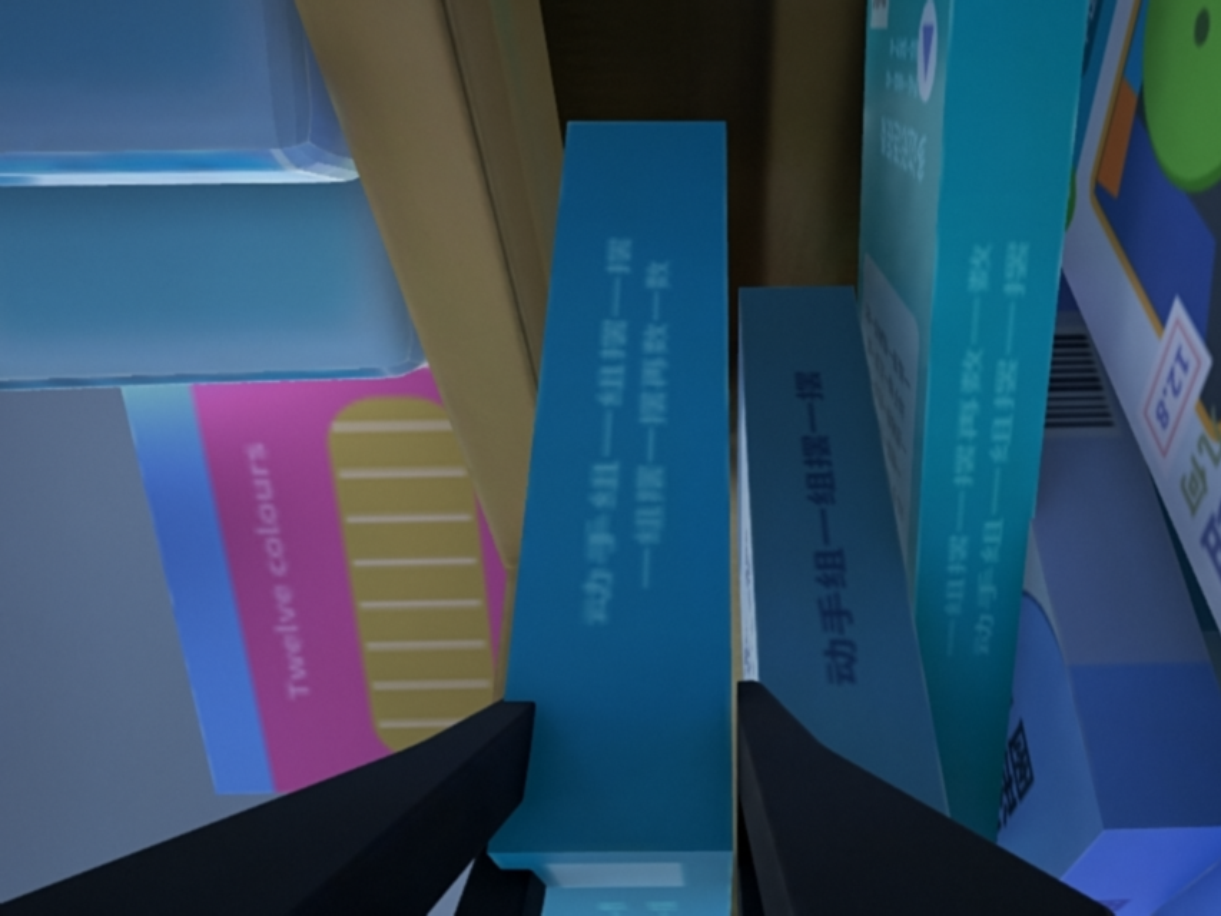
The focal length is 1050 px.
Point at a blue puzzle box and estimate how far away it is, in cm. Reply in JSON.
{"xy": [646, 282], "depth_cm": 15.3}
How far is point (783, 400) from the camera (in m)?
0.204
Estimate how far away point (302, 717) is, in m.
0.465
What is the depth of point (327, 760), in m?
0.473
